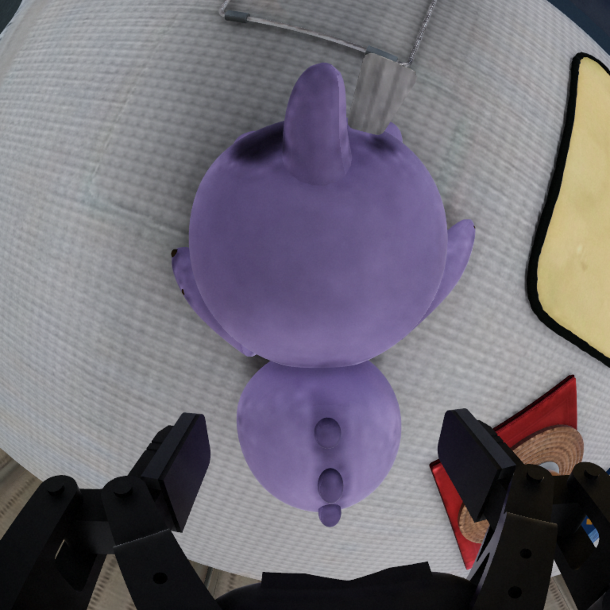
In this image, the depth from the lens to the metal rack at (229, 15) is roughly 15.1 centimeters.
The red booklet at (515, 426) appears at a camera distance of 20.7 centimeters.
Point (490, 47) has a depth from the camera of 15.8 centimeters.
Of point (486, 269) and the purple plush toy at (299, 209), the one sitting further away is point (486, 269).
